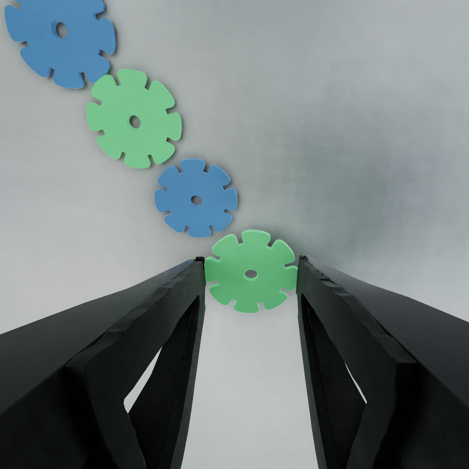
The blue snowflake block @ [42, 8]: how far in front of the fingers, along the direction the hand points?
2.9cm

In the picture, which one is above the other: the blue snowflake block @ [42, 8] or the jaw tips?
The blue snowflake block @ [42, 8]

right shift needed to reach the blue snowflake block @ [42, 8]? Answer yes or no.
No

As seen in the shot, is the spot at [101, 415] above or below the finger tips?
Below

